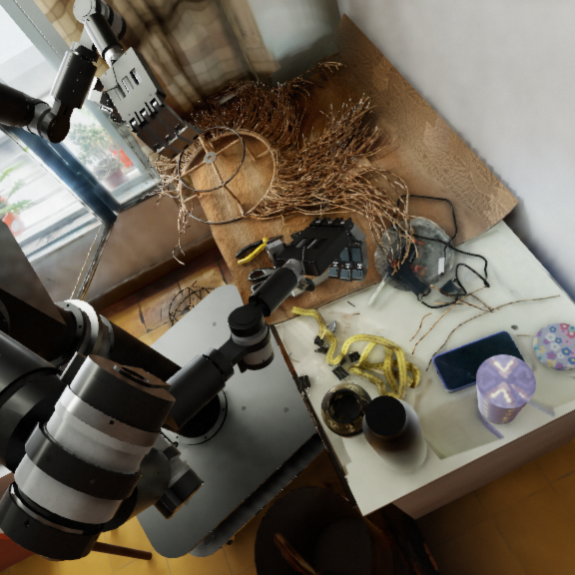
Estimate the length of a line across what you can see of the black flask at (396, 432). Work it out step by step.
True size ≈ 8.4 cm
Endpoints: (375, 450), (417, 416)
Size in the image = √((417 - 375)² + (450 - 416)²) = 54 px
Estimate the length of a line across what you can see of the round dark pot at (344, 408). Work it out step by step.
True size ≈ 9.8 cm
Endpoints: (339, 435), (350, 383)
Size in the image = √((350 - 339)² + (435 - 383)²) = 53 px
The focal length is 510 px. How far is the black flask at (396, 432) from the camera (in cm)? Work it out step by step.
Depth = focal length · true size / size in the image = 510 · 8.4 / 54 = 79.3 cm
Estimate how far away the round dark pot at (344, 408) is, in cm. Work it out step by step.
Depth = focal length · true size / size in the image = 510 · 9.8 / 53 = 94.3 cm
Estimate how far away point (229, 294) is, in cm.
160.1
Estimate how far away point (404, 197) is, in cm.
123.3
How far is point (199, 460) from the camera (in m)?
1.392
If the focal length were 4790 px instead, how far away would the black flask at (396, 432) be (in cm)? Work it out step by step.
Depth = focal length · true size / size in the image = 4790 · 8.4 / 54 = 745.1 cm
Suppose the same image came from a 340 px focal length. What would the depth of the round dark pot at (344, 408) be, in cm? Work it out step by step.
Depth = focal length · true size / size in the image = 340 · 9.8 / 53 = 62.9 cm
